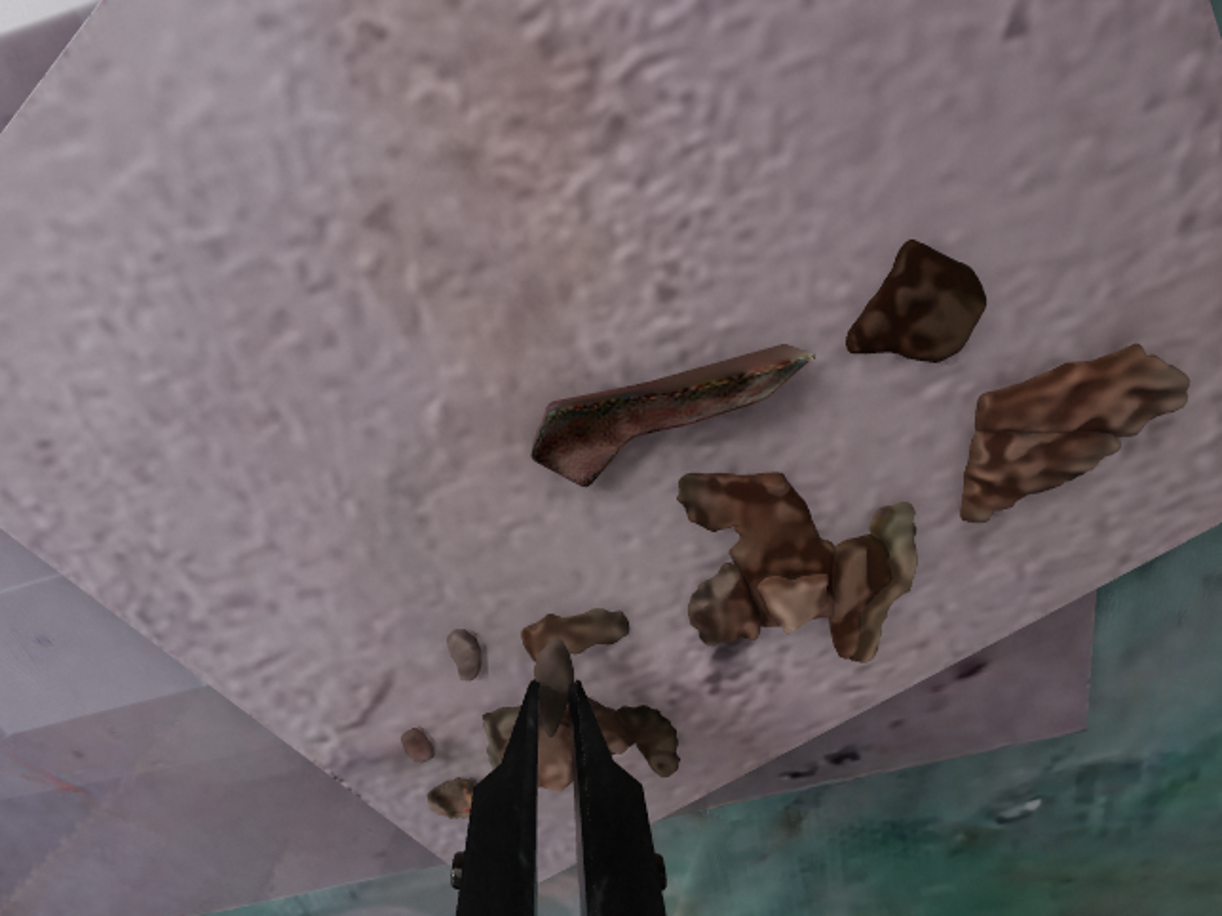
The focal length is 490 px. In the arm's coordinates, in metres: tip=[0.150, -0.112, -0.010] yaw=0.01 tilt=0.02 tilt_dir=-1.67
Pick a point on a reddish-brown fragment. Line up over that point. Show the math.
Reddish-brown fragment: pixel (1124, 405)
Where the gripper would land: (553, 639)
Gap right in the image ≈ 0.141 m
Gap up in the image ≈ 0.073 m
Image right, in the arm's axes = (cos(yaw), sin(yaw)) = (cos(0.01), sin(0.01)) = (1.000, 0.010)
Image up, in the arm's axes = (-sin(yaw), cos(yaw)) = (-0.010, 1.000)
Move = gap right · image right + gap up · image up = 0.141 · (1.000, 0.010) + 0.073 · (-0.010, 1.000) = (0.140, 0.074) m
Goal = tip + move = (0.150, -0.112) + (0.140, 0.074) = (0.290, -0.038) m
Distance to move = √(0.140² + 0.074²) = 0.158 m
Already lined up (within 0.02 m)? 0.158 ≥ 0.02, so no
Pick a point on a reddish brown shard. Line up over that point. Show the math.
Reddish brown shard: pixel (595, 441)
Where the gripper would land: (553, 639)
Gap right in the image ≈ 0.011 m
Gap up in the image ≈ 0.065 m
Image right, in the arm's axes = (cos(yaw), sin(yaw)) = (cos(0.01), sin(0.01)) = (1.000, 0.010)
Image up, in the arm's axes = (-sin(yaw), cos(yaw)) = (-0.010, 1.000)
Move = gap right · image right + gap up · image up = 0.011 · (1.000, 0.010) + 0.065 · (-0.010, 1.000) = (0.010, 0.065) m
Goal = tip + move = (0.150, -0.112) + (0.010, 0.065) = (0.160, -0.047) m
Distance to move = √(0.010² + 0.065²) = 0.066 m
Already lined up (within 0.02 m)? 0.066 ≥ 0.02, so no
